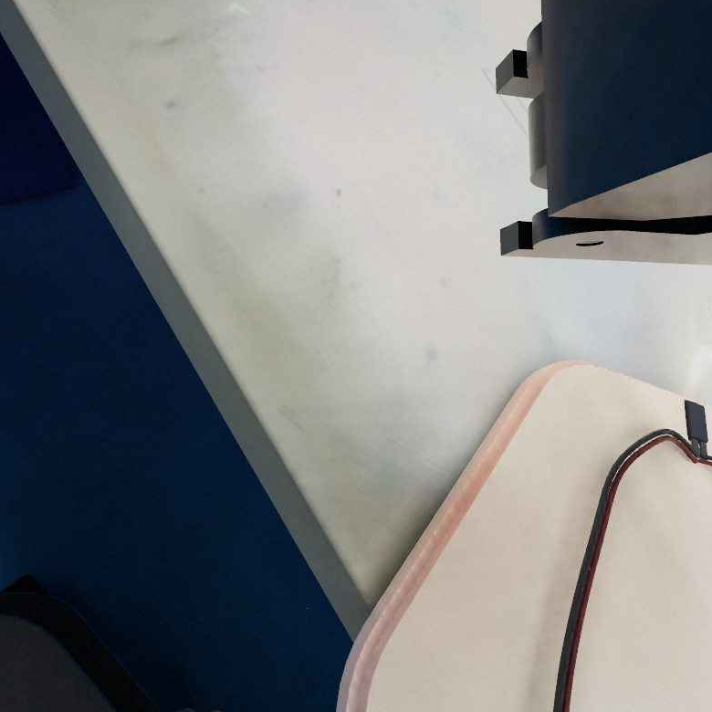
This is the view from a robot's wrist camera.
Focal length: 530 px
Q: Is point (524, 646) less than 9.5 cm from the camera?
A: No.
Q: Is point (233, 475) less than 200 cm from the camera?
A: Yes.
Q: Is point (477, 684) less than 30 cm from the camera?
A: Yes.
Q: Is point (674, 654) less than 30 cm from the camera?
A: Yes.
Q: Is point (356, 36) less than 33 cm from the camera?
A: Yes.
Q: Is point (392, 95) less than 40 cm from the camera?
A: Yes.
